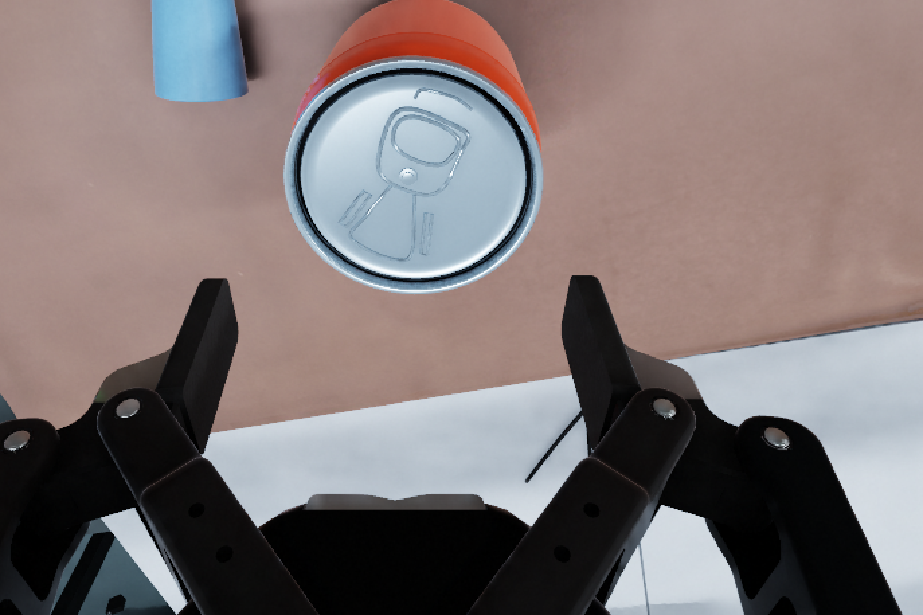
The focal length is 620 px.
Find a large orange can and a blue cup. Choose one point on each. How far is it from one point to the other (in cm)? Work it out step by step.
Large orange can: at (410, 141), depth ≈ 39.0 cm
Blue cup: at (211, 57), depth ≈ 50.8 cm
Offset across the image ≈ 18.3 cm
Depth offset = 50.8 − 39.0 = 11.8 cm
Total distance = √(offset across the image² + depth offset²) = √(18.3² + 11.8²) = 21.8 cm
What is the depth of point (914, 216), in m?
0.623
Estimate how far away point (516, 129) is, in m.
0.390
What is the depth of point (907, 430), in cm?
77.6
